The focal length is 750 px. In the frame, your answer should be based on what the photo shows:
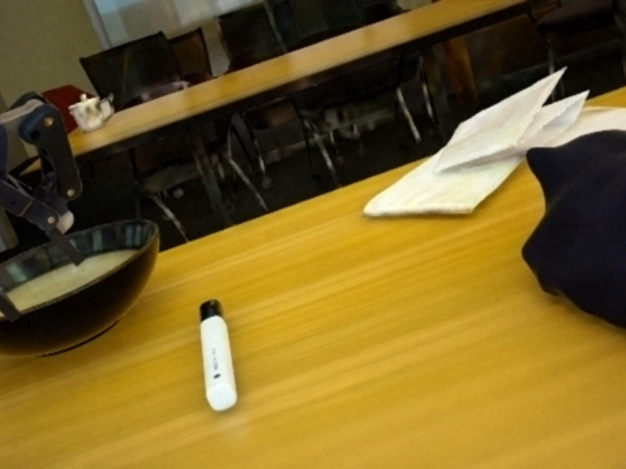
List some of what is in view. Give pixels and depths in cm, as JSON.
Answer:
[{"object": "paper towel", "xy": [507, 138], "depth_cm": 68.7}, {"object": "white marker", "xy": [215, 357], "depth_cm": 47.2}]

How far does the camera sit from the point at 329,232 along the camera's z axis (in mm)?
694

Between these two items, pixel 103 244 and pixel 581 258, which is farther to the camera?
pixel 103 244

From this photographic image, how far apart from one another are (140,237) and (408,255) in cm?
26.0

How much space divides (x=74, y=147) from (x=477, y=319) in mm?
1692

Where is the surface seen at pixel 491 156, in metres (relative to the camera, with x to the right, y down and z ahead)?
(0.169, -0.074, 0.720)

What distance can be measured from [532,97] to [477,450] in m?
0.47

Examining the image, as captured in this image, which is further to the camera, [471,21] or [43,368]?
[471,21]

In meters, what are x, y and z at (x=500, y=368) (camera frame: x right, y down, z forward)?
(0.099, 0.071, 0.400)

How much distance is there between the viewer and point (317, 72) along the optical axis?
180.8 cm

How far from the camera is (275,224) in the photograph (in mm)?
771

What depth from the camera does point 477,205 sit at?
0.64 m

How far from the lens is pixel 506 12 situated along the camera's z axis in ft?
5.97

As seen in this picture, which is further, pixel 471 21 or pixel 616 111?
pixel 471 21

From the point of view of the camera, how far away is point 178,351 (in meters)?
0.55

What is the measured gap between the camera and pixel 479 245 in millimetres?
560

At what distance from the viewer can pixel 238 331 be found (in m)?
0.55

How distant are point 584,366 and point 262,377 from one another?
0.627ft
